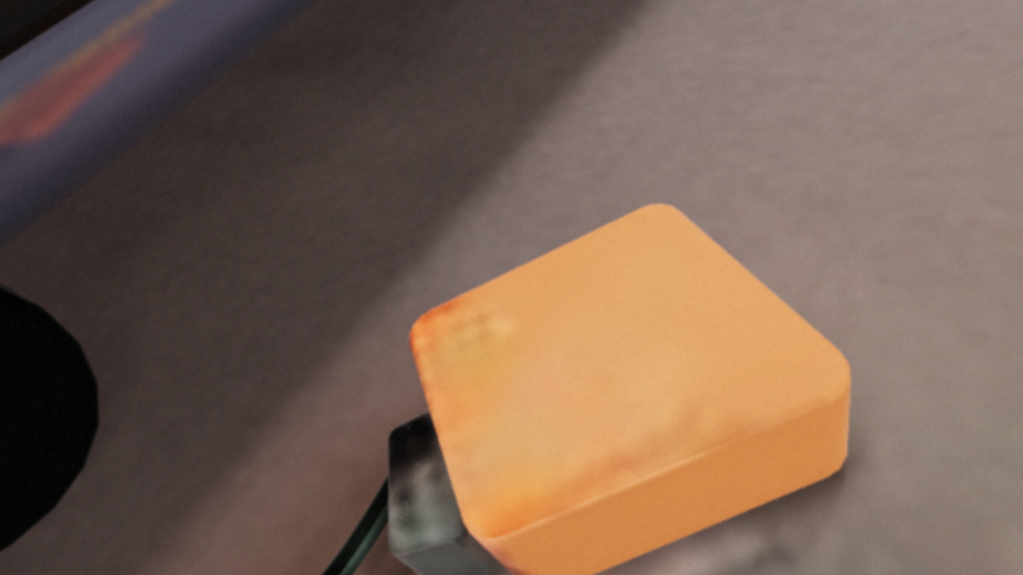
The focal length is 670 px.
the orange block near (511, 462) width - 127mm
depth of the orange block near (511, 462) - 172mm
